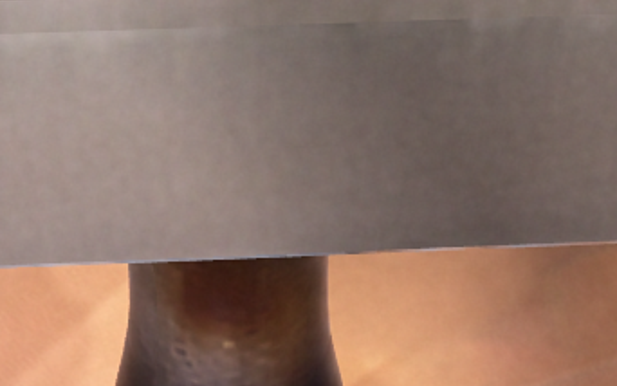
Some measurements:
Query: Going by depth from the camera, is point (53, 280) the nearer one relative to point (583, 100)? Answer yes or no.
Result: no
Query: How far off is point (421, 91) from whoever took this picture? Answer in a sentence.
Result: Relative to the camera, point (421, 91) sits at a depth of 6.3 cm.
Query: Does point (543, 368) lie farther from the camera than point (516, 53)? Answer yes or no.
Result: yes
Query: How far from the camera would you say point (186, 141) is? Answer in a sentence.
Result: The depth at point (186, 141) is 6.3 cm.
Query: distance camera point (395, 370)
Answer in a sentence.
Result: The camera sees point (395, 370) at a depth of 21.7 cm.
Query: Measure how far point (421, 91) and point (543, 368) are from each other. Answer in a sentence.
Result: The segment joining point (421, 91) and point (543, 368) has a length of 16.9 cm.
